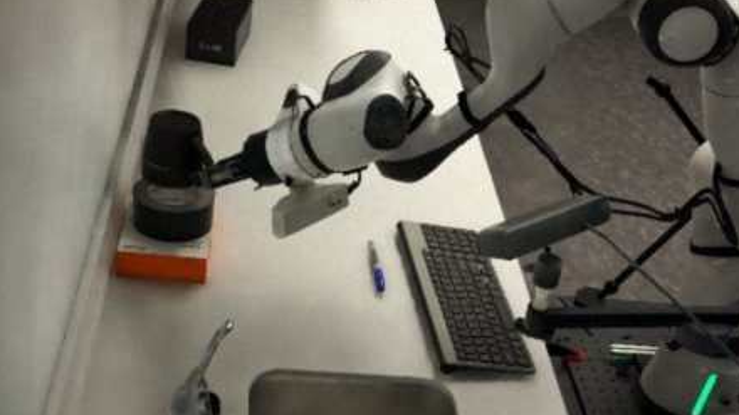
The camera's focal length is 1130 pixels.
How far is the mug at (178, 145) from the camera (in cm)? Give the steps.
True size ~ 11.3 cm
Edge pixels: (178, 110), (178, 189)
Size in pixels = 189 - 110 = 79 px
Depth = focal length * true size / size in pixels = 1130 * 11.3 / 79 = 161.6 cm
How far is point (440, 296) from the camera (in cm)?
163.4
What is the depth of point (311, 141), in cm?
138.4
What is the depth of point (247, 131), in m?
2.03
